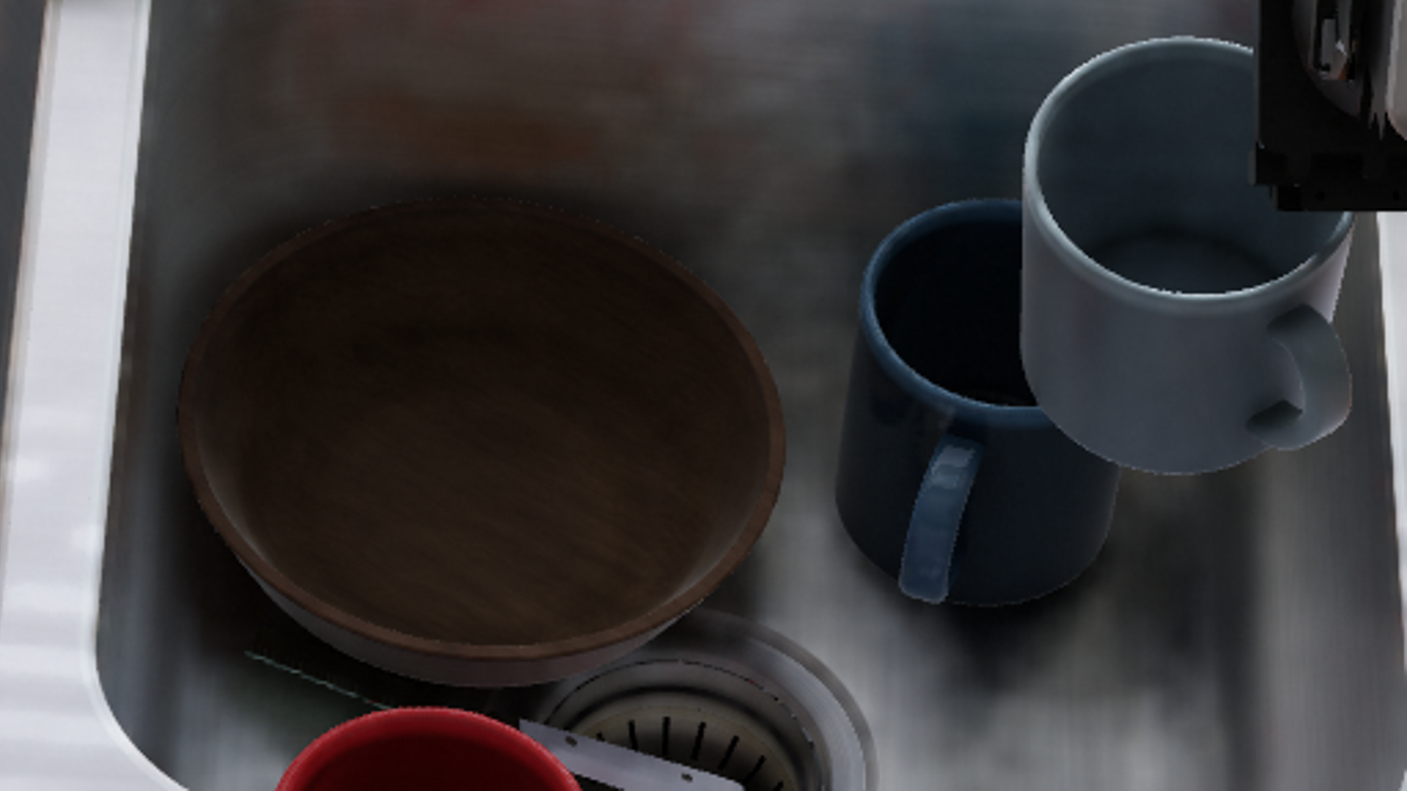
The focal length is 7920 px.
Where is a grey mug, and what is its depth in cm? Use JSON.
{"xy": [1207, 355], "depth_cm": 211.1}
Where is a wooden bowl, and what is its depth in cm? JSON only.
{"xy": [528, 350], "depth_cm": 245.4}
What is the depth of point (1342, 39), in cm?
189.0
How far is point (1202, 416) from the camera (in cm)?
213.6
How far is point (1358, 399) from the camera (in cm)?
226.5
